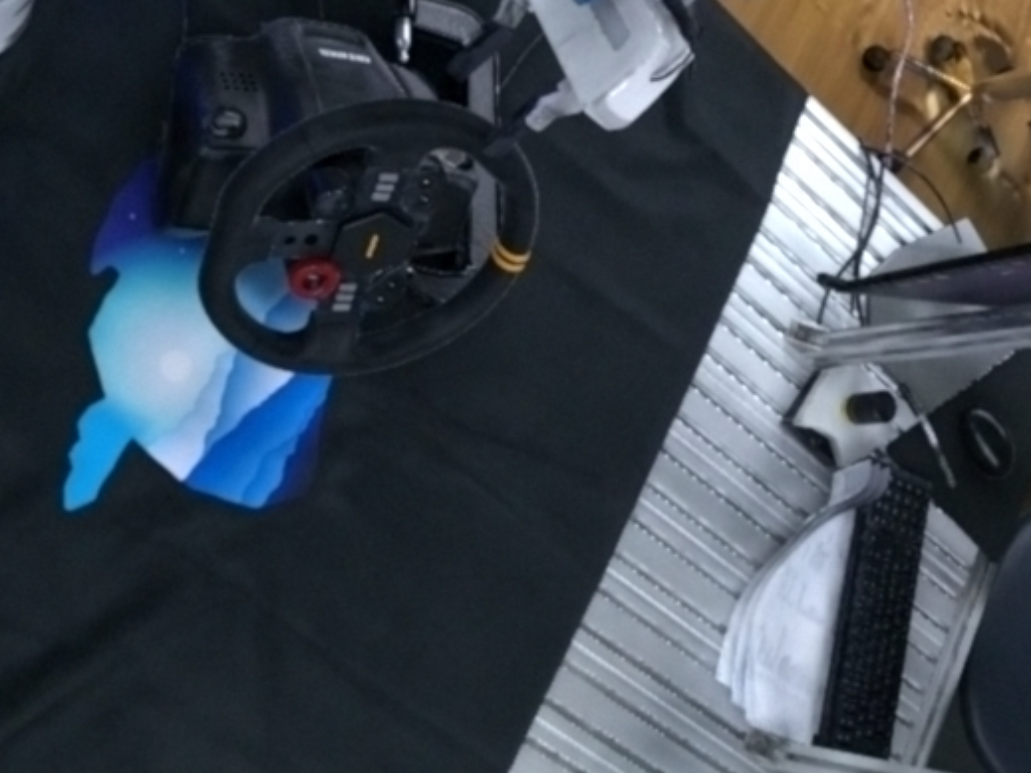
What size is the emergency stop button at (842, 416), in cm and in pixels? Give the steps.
Real size ≈ 10.6 cm
Opposite edges: (806, 383), (875, 447)
Size in the image = √((875 − 806)² + (447 − 383)²) = 94 px
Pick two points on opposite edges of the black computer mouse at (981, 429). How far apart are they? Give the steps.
Real size ≈ 9.8 cm
Opposite edges: (968, 403), (1005, 476)
Size in the image = √((1005 − 968)² + (476 − 403)²) = 82 px
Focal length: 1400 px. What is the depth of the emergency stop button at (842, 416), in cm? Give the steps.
Depth = focal length × real size ÷ size in the image = 1400 × 10.6 ÷ 94 = 157.9 cm
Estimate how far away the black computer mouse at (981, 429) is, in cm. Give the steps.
Depth = focal length × real size ÷ size in the image = 1400 × 9.8 ÷ 82 = 167.3 cm
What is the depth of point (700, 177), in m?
1.50
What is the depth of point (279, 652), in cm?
118.3
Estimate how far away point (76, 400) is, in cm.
112.0
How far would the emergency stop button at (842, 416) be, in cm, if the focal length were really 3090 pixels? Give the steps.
Depth = focal length × real size ÷ size in the image = 3090 × 10.6 ÷ 94 = 348.4 cm
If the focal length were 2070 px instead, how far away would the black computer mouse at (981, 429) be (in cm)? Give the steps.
Depth = focal length × real size ÷ size in the image = 2070 × 9.8 ÷ 82 = 247.4 cm
